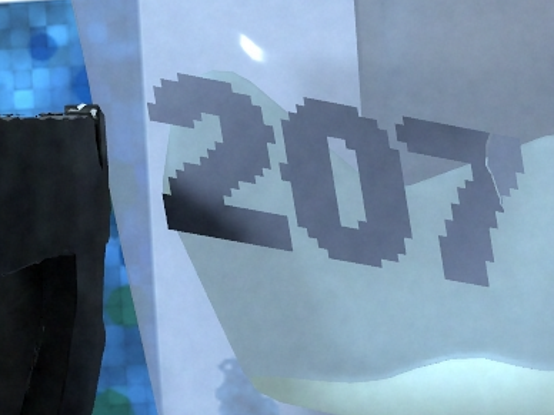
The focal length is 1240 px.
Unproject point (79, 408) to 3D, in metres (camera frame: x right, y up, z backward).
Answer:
(-0.014, -0.014, -0.089)

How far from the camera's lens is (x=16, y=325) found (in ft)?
0.286

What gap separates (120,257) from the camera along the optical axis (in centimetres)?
16.4

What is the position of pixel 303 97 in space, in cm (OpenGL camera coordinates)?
(0.2, 0.8, -9.3)

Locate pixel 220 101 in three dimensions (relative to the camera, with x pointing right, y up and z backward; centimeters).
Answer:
(-0.4, 0.8, -9.4)

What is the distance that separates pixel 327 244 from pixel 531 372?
0.020 m

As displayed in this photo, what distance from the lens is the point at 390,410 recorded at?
0.099 metres

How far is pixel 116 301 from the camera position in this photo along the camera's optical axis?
165mm

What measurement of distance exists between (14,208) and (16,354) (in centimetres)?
1.7

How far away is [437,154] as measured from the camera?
0.305 feet

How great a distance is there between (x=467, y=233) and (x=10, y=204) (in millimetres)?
37

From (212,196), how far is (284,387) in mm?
17

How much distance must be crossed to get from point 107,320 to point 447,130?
0.083 m

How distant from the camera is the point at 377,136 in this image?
0.093 metres

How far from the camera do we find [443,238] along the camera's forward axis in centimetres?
9.4

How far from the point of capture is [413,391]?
99 mm

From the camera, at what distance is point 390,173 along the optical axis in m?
0.093
